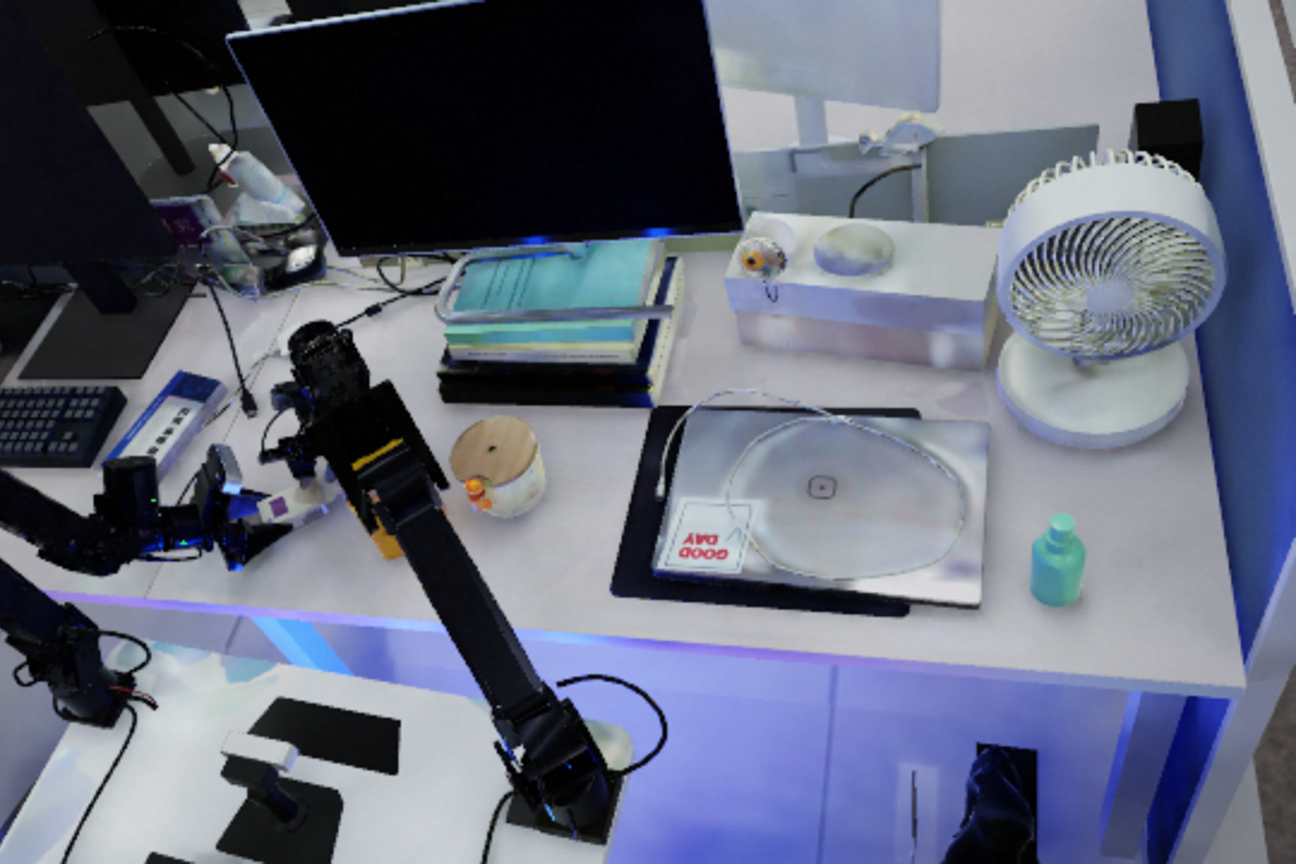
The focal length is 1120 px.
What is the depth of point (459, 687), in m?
2.084
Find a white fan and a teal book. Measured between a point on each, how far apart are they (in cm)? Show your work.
White fan: at (1117, 337), depth ≈ 108.6 cm
Teal book: at (565, 284), depth ≈ 143.2 cm
Offset across the image ≈ 53.1 cm
Depth offset = 143.2 - 108.6 = 34.6 cm
Straight-line distance = sqrt(offset across the image^2 + depth offset^2) = sqrt(53.1^2 + 34.6^2) = 63.4 cm
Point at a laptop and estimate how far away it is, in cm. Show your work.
Location: (906, 512)
Edge pixels: (732, 483), (959, 521)
Span in the image = sqrt((959 - 732)^2 + (521 - 483)^2) = 230 px
Physical span ≈ 23.8 cm
Distance = focal length * physical span / span in the image = 1120 * 23.8 / 230 = 115.9 cm
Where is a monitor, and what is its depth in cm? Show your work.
Location: (512, 109)
Edge pixels: (293, 168), (734, 153)
Span in the image = sqrt((734 - 293)^2 + (168 - 153)^2) = 441 px
Physical span ≈ 52.7 cm
Distance = focal length * physical span / span in the image = 1120 * 52.7 / 441 = 133.8 cm
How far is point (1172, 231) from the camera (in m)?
0.997
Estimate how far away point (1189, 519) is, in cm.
110.0
